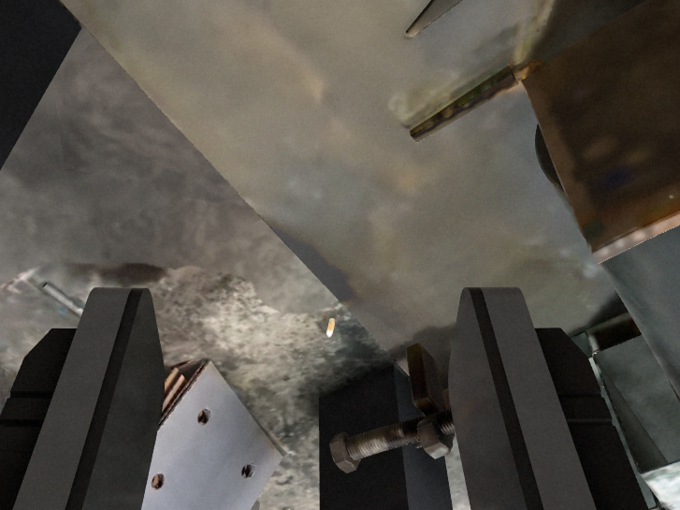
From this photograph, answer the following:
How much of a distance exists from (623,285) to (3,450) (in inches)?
13.07

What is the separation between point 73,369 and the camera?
0.085 meters

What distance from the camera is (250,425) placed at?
49.45 inches

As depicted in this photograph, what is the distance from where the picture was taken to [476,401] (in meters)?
0.094

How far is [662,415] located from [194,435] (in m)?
0.774

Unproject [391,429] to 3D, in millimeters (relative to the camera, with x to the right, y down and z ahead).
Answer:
(34, 114, 501)

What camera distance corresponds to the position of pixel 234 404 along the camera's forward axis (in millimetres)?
1223

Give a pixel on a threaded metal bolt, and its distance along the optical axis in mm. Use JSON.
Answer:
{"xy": [377, 443], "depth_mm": 503}

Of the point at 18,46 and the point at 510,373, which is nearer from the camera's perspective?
the point at 510,373

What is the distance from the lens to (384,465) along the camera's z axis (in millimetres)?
1061

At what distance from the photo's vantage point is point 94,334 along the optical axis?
0.294 feet

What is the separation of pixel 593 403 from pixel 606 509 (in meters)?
0.014

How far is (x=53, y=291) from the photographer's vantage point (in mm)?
1068

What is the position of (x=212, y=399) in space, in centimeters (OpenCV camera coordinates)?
(-19.9, 22.5, 118.5)

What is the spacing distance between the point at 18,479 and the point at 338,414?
3.688ft

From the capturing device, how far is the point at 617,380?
0.527 metres

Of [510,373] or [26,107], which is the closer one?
[510,373]

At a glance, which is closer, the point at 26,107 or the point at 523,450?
the point at 523,450
